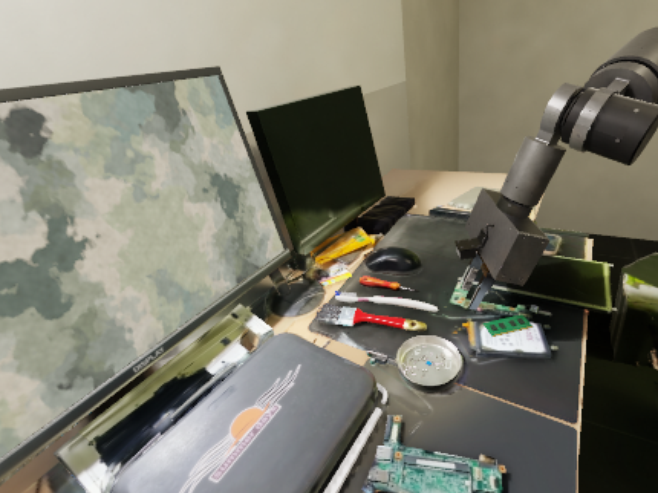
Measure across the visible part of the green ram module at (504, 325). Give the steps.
Real span ≈ 6.7 cm
Edge pixels: (486, 330), (527, 321)
Apparent span = √((527 - 486)² + (330 - 321)²) = 42 px
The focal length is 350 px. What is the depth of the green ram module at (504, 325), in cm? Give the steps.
Distance = focal length · real span / apparent span = 350 · 6.7 / 42 = 55.8 cm
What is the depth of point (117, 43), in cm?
47.6
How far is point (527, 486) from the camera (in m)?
0.356
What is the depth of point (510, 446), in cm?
39.2
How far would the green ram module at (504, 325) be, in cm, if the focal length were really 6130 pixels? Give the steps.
Distance = focal length · real span / apparent span = 6130 · 6.7 / 42 = 977.9 cm
